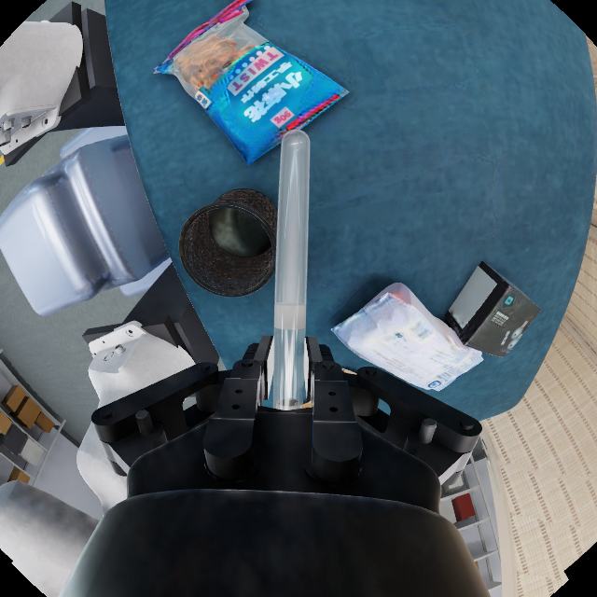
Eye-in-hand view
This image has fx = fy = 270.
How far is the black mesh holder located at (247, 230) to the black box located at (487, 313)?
31.6 cm
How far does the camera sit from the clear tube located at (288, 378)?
14.8 cm
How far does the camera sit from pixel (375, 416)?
10.7 cm
